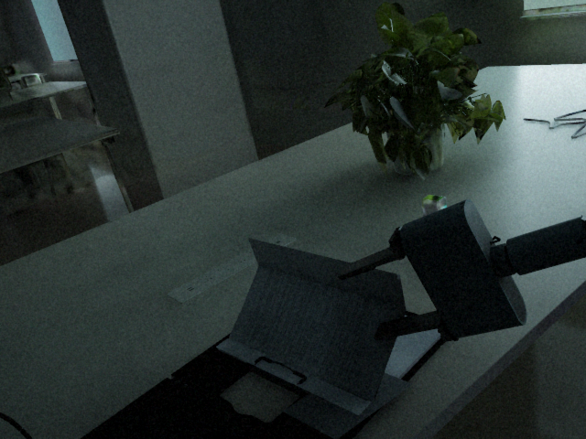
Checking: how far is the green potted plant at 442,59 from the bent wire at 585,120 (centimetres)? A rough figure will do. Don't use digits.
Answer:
Forty-nine centimetres
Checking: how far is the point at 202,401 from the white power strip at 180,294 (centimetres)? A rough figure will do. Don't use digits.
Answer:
Thirty-five centimetres
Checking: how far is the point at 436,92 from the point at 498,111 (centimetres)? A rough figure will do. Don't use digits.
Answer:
Seventeen centimetres
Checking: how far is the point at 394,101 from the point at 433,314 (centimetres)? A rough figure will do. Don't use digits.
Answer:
Seventy-three centimetres
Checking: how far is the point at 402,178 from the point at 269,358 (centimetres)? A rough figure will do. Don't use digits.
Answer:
Seventy-five centimetres
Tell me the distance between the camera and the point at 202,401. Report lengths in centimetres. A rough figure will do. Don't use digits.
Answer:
Eighty-one centimetres
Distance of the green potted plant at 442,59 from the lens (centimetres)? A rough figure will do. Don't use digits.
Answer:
One hundred thirty-six centimetres
